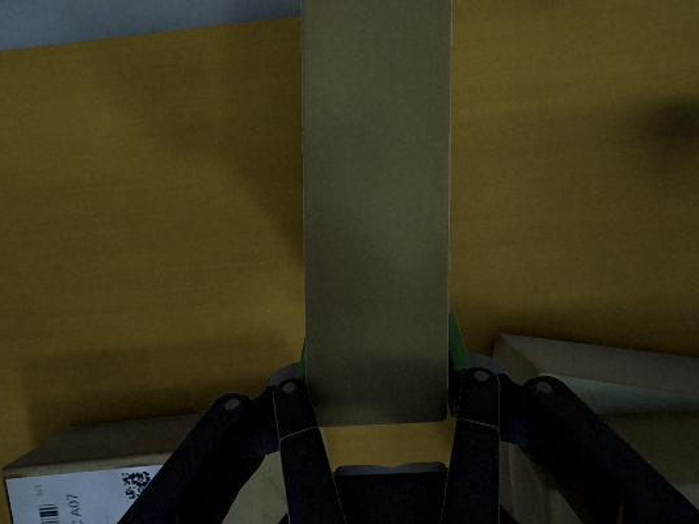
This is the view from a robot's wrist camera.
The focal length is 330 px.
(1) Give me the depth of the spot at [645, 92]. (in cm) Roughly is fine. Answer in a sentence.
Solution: That's 21 cm.
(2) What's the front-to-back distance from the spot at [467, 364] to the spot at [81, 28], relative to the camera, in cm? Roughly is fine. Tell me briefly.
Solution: Something like 11 cm.
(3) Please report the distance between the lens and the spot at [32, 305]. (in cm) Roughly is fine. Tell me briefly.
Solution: Somewhere near 26 cm.
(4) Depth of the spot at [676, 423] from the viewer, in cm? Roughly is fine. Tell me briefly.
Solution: Close to 15 cm.
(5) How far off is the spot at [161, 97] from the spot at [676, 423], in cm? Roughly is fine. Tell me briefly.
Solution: Somewhere around 35 cm.
